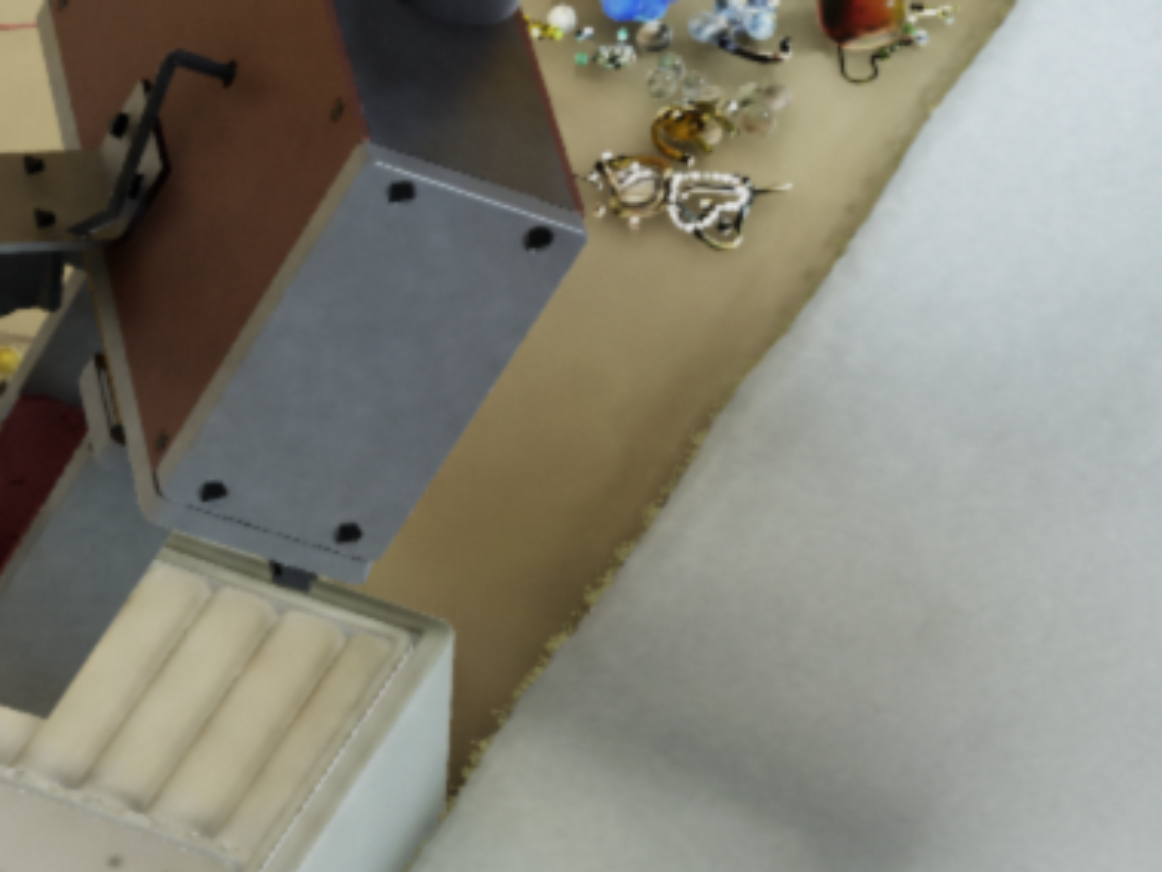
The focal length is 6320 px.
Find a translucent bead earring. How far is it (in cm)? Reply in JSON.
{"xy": [759, 108], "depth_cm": 146.0}
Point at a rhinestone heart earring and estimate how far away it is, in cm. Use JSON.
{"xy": [747, 194], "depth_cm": 143.9}
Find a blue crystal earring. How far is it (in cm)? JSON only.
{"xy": [720, 29], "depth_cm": 147.8}
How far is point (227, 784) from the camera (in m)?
1.231
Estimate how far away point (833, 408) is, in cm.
138.0
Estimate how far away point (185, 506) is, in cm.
108.5
